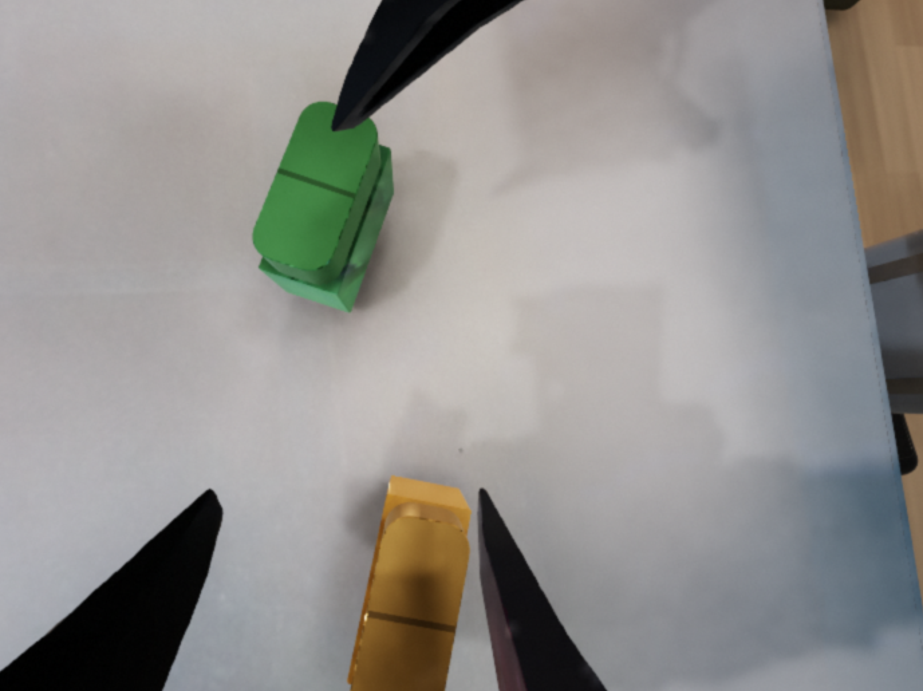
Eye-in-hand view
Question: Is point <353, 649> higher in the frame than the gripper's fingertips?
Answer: No

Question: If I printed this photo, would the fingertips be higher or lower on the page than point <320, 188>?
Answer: Lower

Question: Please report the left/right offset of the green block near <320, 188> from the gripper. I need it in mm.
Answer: Left by 18 mm

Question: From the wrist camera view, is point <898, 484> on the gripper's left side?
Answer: No

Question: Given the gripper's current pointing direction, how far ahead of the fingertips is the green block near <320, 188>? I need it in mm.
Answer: 83 mm

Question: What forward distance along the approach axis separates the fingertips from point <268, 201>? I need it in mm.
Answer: 79 mm

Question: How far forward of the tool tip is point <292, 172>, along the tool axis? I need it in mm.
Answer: 87 mm

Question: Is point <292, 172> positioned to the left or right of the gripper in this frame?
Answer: Left

